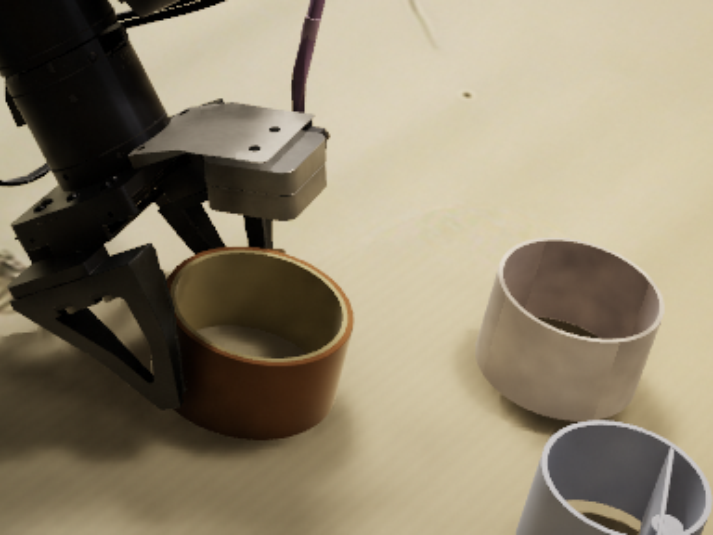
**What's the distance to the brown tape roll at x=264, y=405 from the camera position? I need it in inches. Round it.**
34

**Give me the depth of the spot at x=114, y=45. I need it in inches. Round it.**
34

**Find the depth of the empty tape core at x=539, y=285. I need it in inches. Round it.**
39

